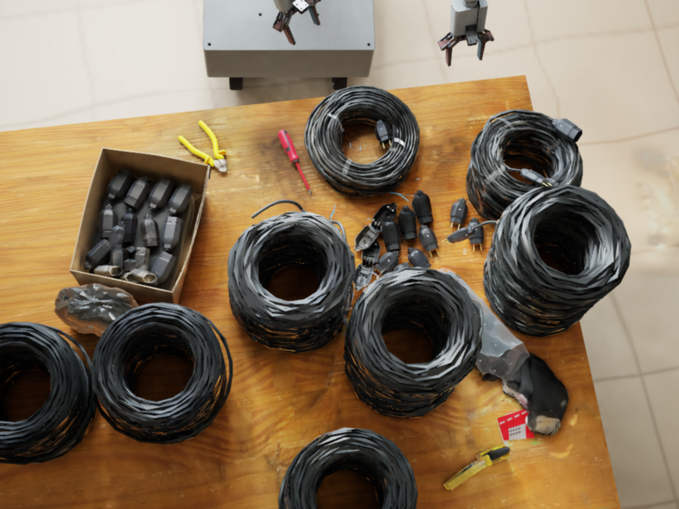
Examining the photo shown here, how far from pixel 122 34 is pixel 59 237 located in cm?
128.6

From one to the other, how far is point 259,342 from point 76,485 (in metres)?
0.559

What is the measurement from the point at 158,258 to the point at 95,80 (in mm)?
1320

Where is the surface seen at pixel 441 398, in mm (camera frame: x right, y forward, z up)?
(255, 2514, -361)

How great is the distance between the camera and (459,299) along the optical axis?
7.402 feet

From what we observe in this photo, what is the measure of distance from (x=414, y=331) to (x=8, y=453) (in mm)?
1028

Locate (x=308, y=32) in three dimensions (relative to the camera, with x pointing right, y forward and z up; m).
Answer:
(-0.102, 3.264, 0.721)

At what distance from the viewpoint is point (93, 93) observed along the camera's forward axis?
3571 millimetres

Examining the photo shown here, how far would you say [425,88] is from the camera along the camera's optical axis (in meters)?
2.795

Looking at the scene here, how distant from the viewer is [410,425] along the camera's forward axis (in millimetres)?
2522

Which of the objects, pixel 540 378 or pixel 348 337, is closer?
pixel 348 337

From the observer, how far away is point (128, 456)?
2457 millimetres

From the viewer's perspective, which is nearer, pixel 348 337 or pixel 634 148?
pixel 348 337

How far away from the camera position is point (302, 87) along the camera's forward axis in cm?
362.9

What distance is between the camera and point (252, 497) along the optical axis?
2.448 meters

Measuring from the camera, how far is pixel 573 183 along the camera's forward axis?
2.548 m

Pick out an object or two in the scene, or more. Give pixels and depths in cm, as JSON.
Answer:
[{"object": "red screwdriver", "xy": [288, 150], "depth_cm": 269.2}, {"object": "socket housing", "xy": [140, 189], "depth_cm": 254.6}, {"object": "black cable coil", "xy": [384, 176], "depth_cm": 263.5}]

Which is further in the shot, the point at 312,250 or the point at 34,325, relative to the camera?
the point at 312,250
